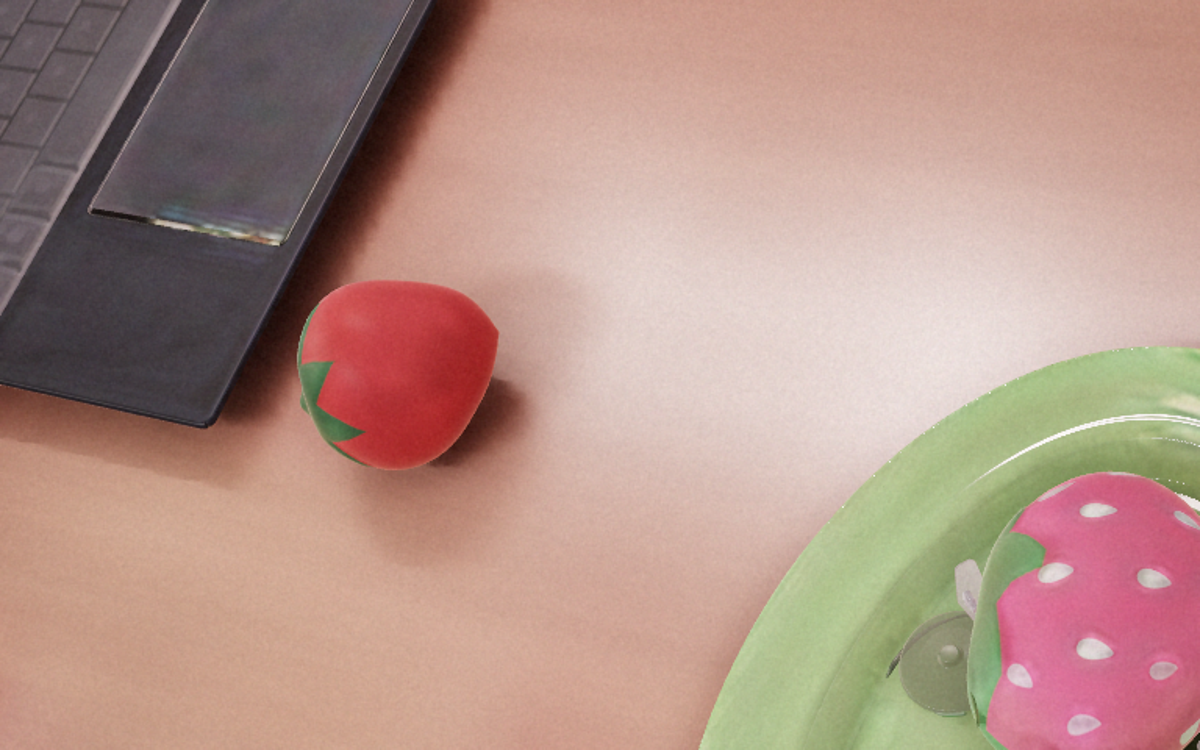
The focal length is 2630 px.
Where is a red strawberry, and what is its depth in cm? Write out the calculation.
Position in the image: (413, 375)
Endpoints: (297, 357), (485, 389)
Size in the image = √((485 − 297)² + (389 − 357)²) = 191 px
Physical size ≈ 5.2 cm
Depth = focal length × physical size / size in the image = 2630 × 5.2 / 191 = 71.6 cm
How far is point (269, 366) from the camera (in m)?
0.778
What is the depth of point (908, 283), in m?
0.710
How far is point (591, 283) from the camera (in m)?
0.750
